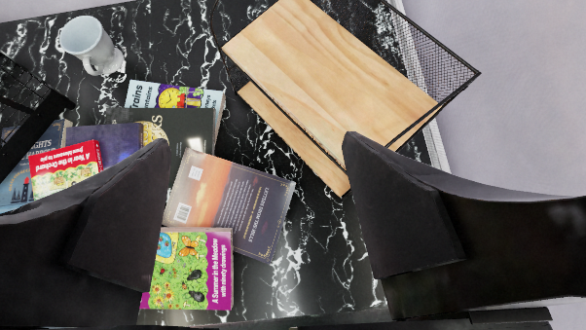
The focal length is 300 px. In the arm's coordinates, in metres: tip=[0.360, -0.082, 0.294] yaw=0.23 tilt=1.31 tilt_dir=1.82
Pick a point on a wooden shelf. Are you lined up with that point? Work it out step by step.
Wooden shelf: at (310, 60)
Where the gripper would land if it went straight down: (284, 206)
Offset right in the picture: about 0.055 m
Offset up in the picture: about 0.195 m
Picture right, in the arm's axes = (cos(yaw), sin(yaw)) = (cos(0.23), sin(0.23)) = (0.974, 0.228)
Picture up, in the arm's axes = (-sin(yaw), cos(yaw)) = (-0.228, 0.974)
Move = offset right * picture right + offset up * picture up = 0.055 * (0.974, 0.228) + 0.195 * (-0.228, 0.974) = (0.009, 0.202) m
New position = tip + move = (0.360, -0.082) + (0.009, 0.202) = (0.369, 0.120) m
Length of the move = sqrt(0.009^2 + 0.202^2) = 0.202 m
Lined up (within 0.02 m)? 0.202 >= 0.02, so no
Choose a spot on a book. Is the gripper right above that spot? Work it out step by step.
Book: at (252, 206)
Where the gripper would land if it went straight down: (284, 206)
Offset right in the picture: about -0.056 m
Offset up in the picture: about 0.003 m
Picture right, in the arm's axes = (cos(yaw), sin(yaw)) = (cos(0.23), sin(0.23)) = (0.974, 0.228)
Picture up, in the arm's axes = (-sin(yaw), cos(yaw)) = (-0.228, 0.974)
Move = offset right * picture right + offset up * picture up = -0.056 * (0.974, 0.228) + 0.003 * (-0.228, 0.974) = (-0.055, -0.010) m
New position = tip + move = (0.360, -0.082) + (-0.055, -0.010) = (0.305, -0.092) m
Length of the move = sqrt((-0.055)^2 + (-0.010)^2) = 0.056 m
Lined up (within 0.02 m)? 0.056 >= 0.02, so no
